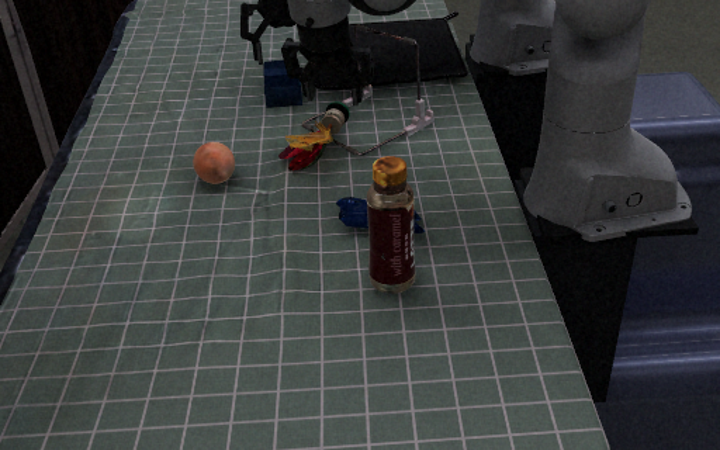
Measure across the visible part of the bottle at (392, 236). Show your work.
True size ≈ 5.3 cm
Edges: (368, 237), (413, 236)
Apparent size = sqrt((413 - 368)^2 + (237 - 236)^2) = 45 px
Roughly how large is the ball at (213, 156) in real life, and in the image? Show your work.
True size ≈ 6.2 cm
Edges: (213, 142), (213, 184)
Apparent size = 184 - 142 = 42 px
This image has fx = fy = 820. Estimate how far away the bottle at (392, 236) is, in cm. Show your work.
Distance = focal length * true size / apparent size = 820 * 5.3 / 45 = 96.6 cm
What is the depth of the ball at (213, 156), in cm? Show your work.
Distance = focal length * true size / apparent size = 820 * 6.2 / 42 = 121.0 cm
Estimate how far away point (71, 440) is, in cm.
84.7
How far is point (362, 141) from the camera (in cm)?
131.9
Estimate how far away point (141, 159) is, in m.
1.30
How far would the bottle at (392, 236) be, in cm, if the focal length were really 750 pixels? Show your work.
Distance = focal length * true size / apparent size = 750 * 5.3 / 45 = 88.3 cm
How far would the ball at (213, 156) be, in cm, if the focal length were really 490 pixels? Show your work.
Distance = focal length * true size / apparent size = 490 * 6.2 / 42 = 72.3 cm
